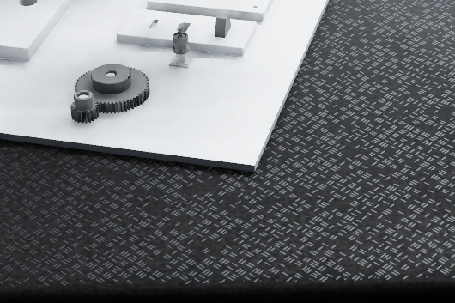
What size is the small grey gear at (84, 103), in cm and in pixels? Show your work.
Actual size ≈ 2.6 cm
Endpoints: (84, 90), (84, 121)
Apparent size = 121 − 90 = 31 px
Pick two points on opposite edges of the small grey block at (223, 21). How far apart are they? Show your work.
Actual size ≈ 2.2 cm
Endpoints: (222, 37), (224, 12)
Apparent size = √((224 − 222)² + (37 − 12)²) = 25 px
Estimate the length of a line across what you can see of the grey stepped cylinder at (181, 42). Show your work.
Actual size ≈ 2.4 cm
Endpoints: (181, 27), (181, 54)
Apparent size = 54 − 27 = 27 px
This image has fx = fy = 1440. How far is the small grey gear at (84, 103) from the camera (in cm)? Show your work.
Distance = focal length × actual size ÷ apparent size = 1440 × 2.6 ÷ 31 = 120.8 cm
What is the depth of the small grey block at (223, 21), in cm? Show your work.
Distance = focal length × actual size ÷ apparent size = 1440 × 2.2 ÷ 25 = 126.7 cm
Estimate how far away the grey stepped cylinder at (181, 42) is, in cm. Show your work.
Distance = focal length × actual size ÷ apparent size = 1440 × 2.4 ÷ 27 = 128.0 cm
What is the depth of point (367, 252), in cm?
103.8
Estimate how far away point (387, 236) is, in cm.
105.5
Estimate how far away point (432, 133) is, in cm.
116.8
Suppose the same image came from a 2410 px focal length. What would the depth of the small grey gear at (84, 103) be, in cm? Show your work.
Distance = focal length × actual size ÷ apparent size = 2410 × 2.6 ÷ 31 = 202.1 cm
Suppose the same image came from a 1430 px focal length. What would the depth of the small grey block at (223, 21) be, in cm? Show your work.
Distance = focal length × actual size ÷ apparent size = 1430 × 2.2 ÷ 25 = 125.8 cm
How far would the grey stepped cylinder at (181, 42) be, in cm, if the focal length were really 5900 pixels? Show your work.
Distance = focal length × actual size ÷ apparent size = 5900 × 2.4 ÷ 27 = 524.4 cm
